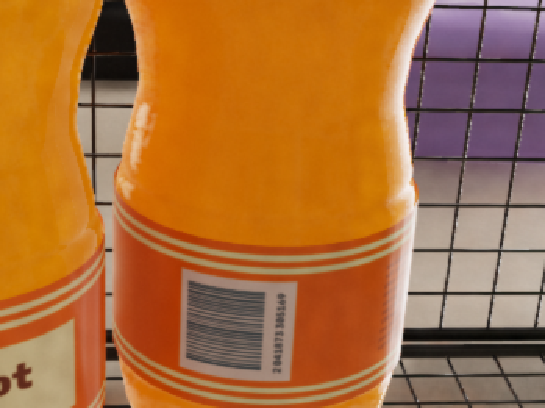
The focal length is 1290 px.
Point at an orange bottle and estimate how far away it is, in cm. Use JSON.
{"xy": [291, 96], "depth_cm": 23.3}
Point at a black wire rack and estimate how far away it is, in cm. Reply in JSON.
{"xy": [537, 350], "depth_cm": 33.7}
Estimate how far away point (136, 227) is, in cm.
25.4
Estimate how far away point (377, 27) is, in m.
0.229
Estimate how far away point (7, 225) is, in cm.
21.6
